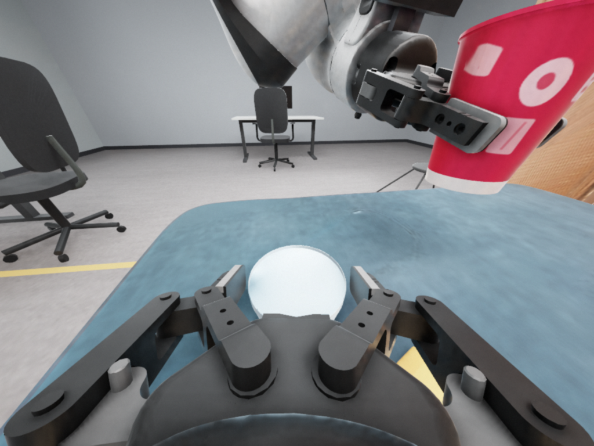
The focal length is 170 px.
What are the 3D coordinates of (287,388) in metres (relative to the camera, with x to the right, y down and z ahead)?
(-0.003, 0.047, 0.050)

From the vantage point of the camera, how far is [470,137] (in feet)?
0.362

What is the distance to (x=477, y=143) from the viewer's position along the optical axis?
0.112 m

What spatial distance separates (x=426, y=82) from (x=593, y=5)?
0.218ft

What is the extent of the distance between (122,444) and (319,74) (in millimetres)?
374

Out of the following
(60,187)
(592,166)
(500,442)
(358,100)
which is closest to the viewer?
(500,442)

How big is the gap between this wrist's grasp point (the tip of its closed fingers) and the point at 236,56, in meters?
0.279

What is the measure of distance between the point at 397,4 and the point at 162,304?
30.5 centimetres

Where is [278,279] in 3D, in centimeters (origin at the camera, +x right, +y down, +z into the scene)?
(-1.5, 4.6, 14.5)

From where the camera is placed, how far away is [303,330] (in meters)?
0.071

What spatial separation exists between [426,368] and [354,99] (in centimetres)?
27.6

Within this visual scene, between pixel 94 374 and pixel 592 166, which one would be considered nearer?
pixel 94 374

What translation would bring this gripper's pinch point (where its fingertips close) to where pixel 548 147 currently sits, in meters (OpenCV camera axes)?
(0.619, -0.229, 0.283)

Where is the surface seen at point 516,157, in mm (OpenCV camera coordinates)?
(147, -44, 117)

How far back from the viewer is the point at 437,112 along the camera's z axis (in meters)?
0.123

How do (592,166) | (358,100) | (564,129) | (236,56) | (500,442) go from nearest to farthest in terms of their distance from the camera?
(500,442)
(358,100)
(236,56)
(592,166)
(564,129)

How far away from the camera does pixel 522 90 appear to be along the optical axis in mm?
99

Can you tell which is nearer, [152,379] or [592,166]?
[152,379]

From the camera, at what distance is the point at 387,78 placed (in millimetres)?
133

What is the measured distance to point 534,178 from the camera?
45.1 cm

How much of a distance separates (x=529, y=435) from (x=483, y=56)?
17.2 cm

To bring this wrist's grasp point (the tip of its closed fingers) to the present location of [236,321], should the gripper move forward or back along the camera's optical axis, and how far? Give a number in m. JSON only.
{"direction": "back", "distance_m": 0.081}

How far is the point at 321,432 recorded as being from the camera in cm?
2.1

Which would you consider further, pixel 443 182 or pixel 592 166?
pixel 592 166

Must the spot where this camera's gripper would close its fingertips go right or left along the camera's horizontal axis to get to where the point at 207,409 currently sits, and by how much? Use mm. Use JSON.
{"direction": "left", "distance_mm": 23}

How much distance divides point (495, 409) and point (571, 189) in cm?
63.7

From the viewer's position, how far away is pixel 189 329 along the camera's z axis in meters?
0.092
